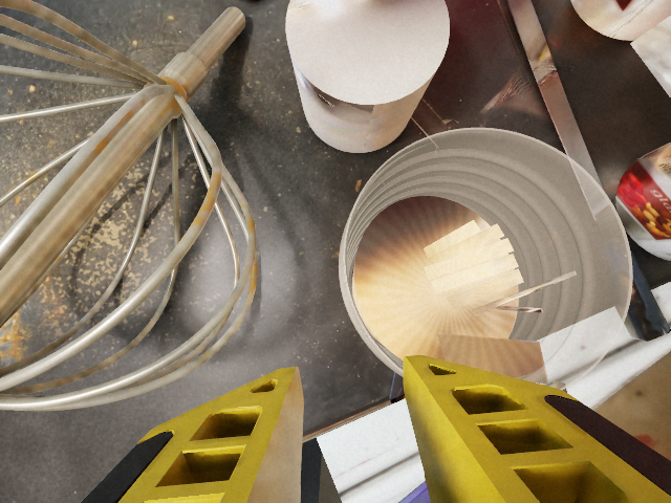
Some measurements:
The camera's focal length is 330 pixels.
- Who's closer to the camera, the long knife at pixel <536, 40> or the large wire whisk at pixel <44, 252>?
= large wire whisk
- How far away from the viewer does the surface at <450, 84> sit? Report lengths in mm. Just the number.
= 364
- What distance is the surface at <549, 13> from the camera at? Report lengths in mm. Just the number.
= 371
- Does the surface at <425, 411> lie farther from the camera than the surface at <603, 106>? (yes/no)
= No
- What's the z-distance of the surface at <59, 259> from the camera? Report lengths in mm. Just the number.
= 326
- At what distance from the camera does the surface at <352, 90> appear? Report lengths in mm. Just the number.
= 251
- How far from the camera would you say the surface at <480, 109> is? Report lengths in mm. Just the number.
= 362
